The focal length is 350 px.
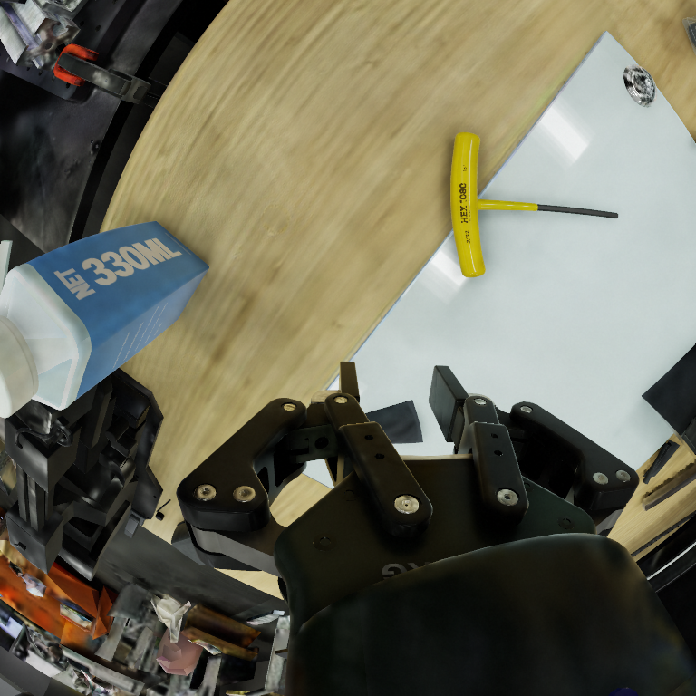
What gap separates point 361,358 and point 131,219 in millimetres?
186

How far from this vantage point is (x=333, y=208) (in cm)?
19.0

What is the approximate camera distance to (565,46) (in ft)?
0.417

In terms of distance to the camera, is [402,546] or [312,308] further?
[312,308]

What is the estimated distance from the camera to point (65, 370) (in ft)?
0.355

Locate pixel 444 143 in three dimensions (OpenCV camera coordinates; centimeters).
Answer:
(5.4, -11.4, 16.7)

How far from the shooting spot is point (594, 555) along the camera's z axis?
0.035 meters

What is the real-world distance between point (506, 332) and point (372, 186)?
120mm

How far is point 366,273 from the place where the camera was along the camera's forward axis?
20.4cm

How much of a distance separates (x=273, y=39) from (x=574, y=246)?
22.0 centimetres

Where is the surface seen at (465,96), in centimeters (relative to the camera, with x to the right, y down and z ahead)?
(6.6, -14.1, 15.4)

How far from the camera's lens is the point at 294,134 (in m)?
0.172

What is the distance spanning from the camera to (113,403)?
0.760ft

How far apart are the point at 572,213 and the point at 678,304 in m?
0.128

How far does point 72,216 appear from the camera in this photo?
214 mm

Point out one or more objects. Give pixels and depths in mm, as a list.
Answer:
- yellow hex key (467,207): 166 mm
- shiny metallic cap (635,82): 121 mm

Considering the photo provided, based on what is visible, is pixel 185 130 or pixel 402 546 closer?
pixel 402 546

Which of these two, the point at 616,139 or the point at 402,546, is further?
the point at 616,139
